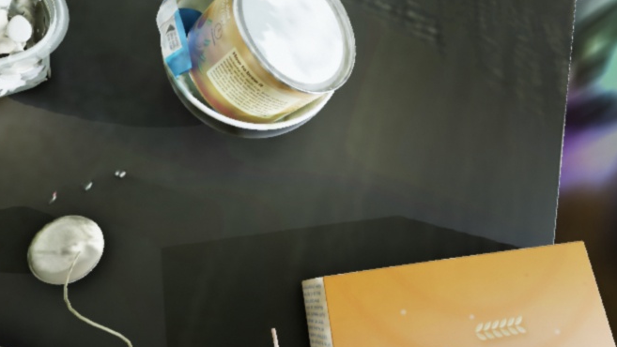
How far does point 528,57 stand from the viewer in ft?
1.402

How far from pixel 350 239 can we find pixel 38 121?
22.9 cm

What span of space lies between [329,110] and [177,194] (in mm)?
134

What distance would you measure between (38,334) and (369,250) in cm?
21.8

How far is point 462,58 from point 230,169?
0.772ft

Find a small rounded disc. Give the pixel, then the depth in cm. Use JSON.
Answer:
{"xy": [56, 259], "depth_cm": 24.9}

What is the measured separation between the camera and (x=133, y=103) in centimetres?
31.1

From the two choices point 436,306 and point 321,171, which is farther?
point 321,171

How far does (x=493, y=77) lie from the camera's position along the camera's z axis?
0.409 m

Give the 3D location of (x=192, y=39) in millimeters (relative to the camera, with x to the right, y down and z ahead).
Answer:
(-70, -81, 265)

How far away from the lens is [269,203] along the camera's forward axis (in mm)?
318

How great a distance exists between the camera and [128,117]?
1.006 feet

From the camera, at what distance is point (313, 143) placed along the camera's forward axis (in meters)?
0.341

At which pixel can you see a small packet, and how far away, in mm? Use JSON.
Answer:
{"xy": [168, 16], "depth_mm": 241}

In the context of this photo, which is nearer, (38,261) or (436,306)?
(38,261)

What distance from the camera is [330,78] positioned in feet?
0.862

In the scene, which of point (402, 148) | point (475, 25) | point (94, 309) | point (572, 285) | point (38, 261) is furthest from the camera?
point (475, 25)

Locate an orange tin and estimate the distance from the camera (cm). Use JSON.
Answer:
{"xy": [260, 91], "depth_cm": 24.7}

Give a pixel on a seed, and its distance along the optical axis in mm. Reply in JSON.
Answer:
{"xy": [16, 27], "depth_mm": 249}

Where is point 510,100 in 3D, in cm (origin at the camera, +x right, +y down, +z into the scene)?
(18.0, -6.5, 40.6)

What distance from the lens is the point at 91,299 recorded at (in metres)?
0.270
